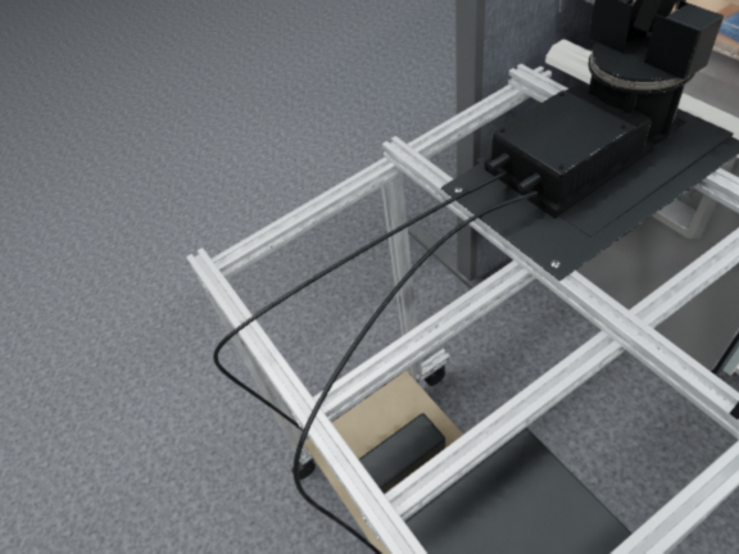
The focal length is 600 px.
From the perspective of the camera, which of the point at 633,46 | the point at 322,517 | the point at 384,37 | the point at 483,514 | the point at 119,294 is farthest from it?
the point at 384,37

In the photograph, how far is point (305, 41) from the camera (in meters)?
2.002

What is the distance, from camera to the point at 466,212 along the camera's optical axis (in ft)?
2.004

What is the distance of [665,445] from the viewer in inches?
40.98

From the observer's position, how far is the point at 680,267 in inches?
39.55

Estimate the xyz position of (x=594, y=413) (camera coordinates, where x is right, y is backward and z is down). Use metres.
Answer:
(0.400, -1.089, 0.244)

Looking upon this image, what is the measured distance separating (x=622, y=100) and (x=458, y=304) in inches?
10.04

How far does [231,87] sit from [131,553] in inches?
54.88

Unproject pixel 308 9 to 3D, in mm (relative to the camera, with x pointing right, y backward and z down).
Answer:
(-220, -2135, -963)

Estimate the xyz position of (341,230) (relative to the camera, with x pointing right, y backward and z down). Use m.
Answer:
(-0.068, -1.441, -0.113)

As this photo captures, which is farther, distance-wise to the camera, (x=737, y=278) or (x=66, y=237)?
(x=66, y=237)

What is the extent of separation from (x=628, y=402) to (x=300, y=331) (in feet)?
2.108

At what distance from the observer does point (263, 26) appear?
2105mm

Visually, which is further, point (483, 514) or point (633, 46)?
point (483, 514)

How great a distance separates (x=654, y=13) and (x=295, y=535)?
90.4cm

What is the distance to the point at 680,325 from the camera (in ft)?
3.541

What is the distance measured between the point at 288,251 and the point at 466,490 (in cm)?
85.0

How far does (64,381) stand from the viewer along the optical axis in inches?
49.65

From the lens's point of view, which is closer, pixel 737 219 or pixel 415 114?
pixel 737 219

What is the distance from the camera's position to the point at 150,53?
2094mm

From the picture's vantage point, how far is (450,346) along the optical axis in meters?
1.206

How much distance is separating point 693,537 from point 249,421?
77.0 cm

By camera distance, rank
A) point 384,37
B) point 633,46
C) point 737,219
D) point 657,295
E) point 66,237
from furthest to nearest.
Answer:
point 384,37, point 66,237, point 737,219, point 633,46, point 657,295
